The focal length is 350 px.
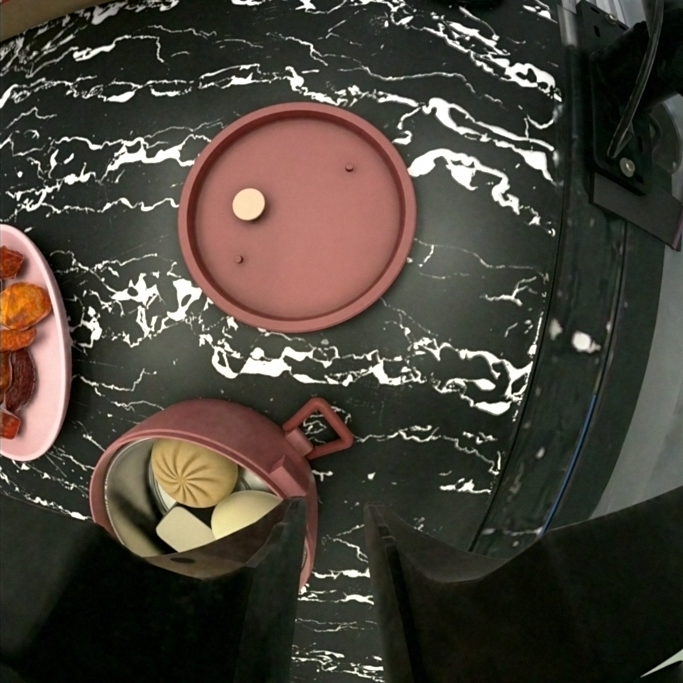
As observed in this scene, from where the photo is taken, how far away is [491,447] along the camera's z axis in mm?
231

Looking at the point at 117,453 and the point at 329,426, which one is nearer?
the point at 117,453

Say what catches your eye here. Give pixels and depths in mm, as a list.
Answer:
- dark red food (25, 383): 204 mm

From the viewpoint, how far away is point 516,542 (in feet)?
0.817

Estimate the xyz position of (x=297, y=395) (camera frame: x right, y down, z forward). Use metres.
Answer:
(-0.028, 0.034, 0.224)

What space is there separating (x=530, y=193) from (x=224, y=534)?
0.300m

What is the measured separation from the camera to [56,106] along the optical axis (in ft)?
0.621

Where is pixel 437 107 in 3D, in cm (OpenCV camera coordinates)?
(6.5, -15.9, 19.8)

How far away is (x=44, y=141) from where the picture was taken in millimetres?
194

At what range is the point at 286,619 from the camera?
7.4cm

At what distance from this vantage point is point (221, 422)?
18.5cm

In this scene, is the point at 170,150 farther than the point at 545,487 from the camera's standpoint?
No

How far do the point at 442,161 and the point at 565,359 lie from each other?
0.166m

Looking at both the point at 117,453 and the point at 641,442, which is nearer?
the point at 117,453

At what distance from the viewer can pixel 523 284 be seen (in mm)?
215

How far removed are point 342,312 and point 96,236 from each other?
0.622ft

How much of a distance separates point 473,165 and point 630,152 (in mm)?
148

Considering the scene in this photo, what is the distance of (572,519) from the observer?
244mm
